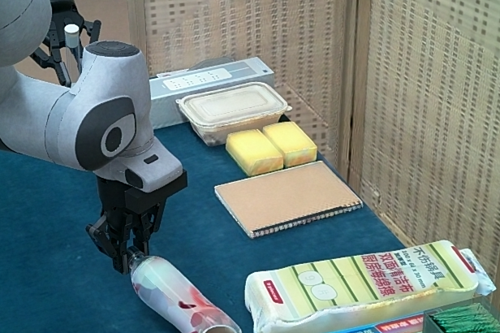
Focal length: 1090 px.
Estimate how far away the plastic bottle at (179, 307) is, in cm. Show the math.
True size ~ 5.9 cm
Opposite edges: (167, 320), (197, 289)
Size in the image = sqrt((197 - 167)**2 + (320 - 289)**2) = 43 px
Depth = focal length * true size / size in the image = 1090 * 5.9 / 43 = 149.6 cm
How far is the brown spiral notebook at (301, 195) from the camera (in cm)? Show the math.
True size ~ 21.0 cm
Opposite edges: (230, 213), (345, 185)
Size in the image = sqrt((345 - 230)**2 + (213 - 185)**2) = 118 px
Depth = focal length * true size / size in the image = 1090 * 21.0 / 118 = 194.0 cm
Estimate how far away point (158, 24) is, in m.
2.23
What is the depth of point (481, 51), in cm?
205.5
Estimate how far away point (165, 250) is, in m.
1.73
